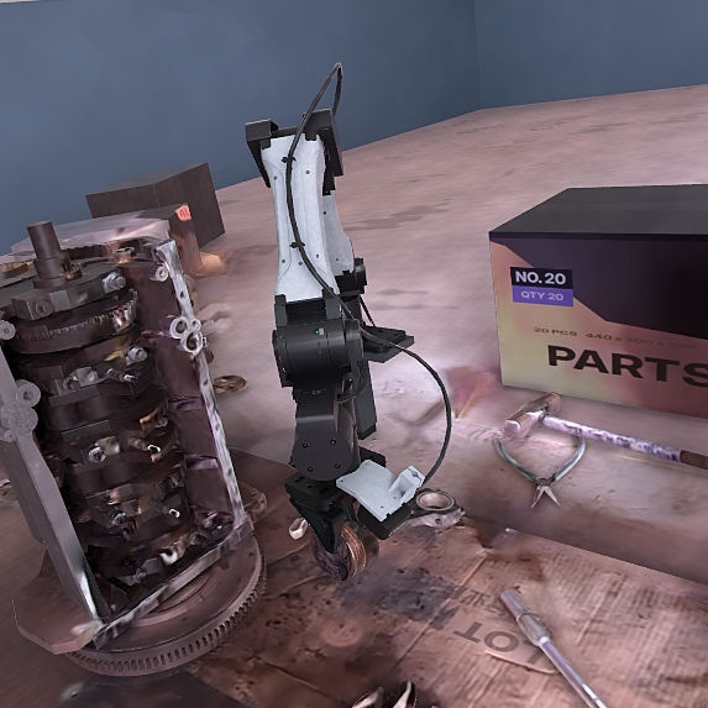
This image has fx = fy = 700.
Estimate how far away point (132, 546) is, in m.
0.796
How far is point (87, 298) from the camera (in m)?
0.678
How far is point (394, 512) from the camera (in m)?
0.714
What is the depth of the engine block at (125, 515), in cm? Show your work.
True size ~ 44.6 cm
Endpoints: (31, 258), (180, 664)
Size in pixels = sqrt((180 - 31)**2 + (664 - 258)**2) = 432 px
Distance = focal length * true size / size in pixels = 700 * 44.6 / 432 = 72.3 cm
